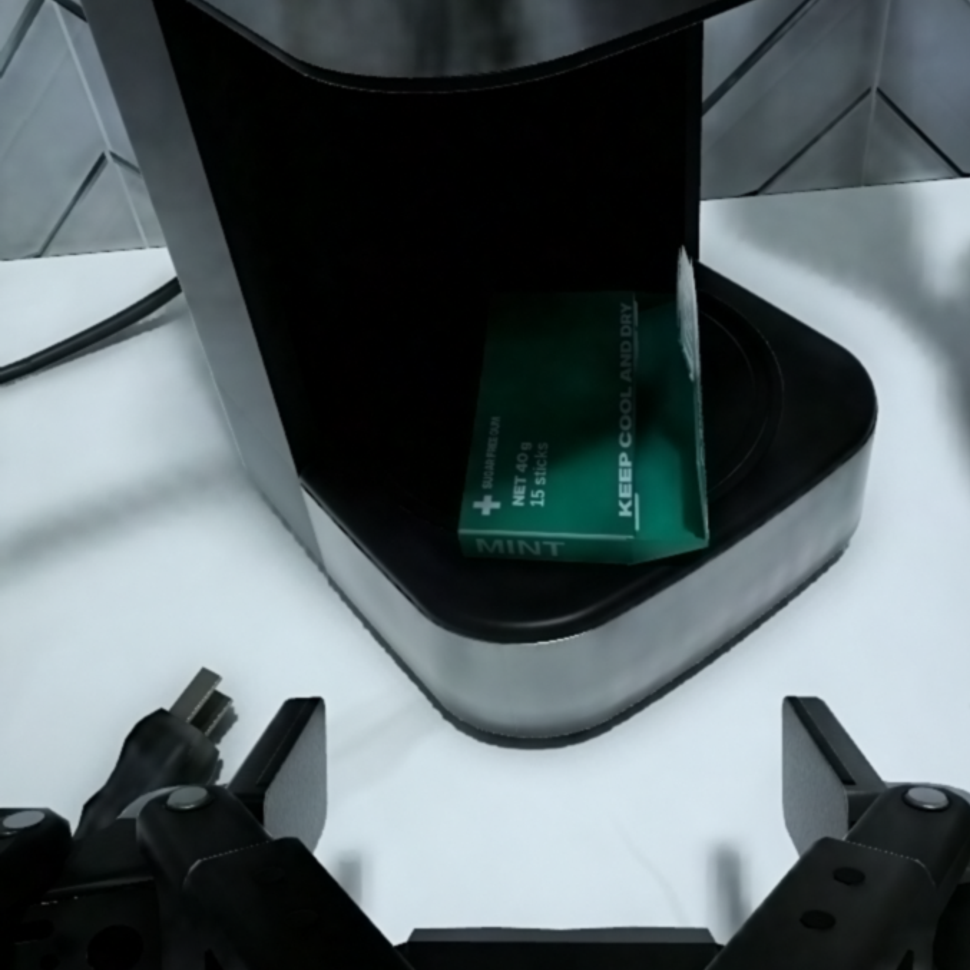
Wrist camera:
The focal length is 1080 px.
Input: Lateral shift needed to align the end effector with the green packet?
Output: 1.6 centimetres to the right
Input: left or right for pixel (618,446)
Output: right
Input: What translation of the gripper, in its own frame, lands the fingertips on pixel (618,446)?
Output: 1.5 centimetres to the right, then 4.0 centimetres up, then 7.9 centimetres forward
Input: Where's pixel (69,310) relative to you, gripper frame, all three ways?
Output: 18.8 centimetres to the left, then 7.3 centimetres up, then 24.8 centimetres forward
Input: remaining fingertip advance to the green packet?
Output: about 7.4 centimetres
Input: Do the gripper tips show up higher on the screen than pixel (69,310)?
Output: no
